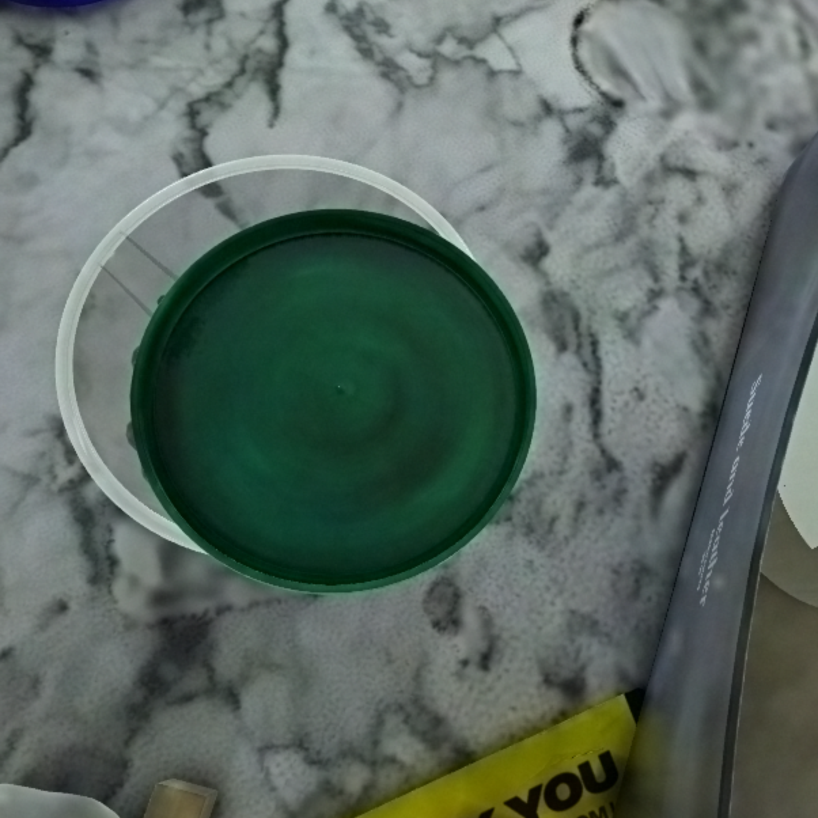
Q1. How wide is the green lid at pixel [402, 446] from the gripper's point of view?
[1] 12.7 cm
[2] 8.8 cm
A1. 2

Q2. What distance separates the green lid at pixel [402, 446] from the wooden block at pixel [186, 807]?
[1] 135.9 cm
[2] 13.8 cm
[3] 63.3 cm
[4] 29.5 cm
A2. 2

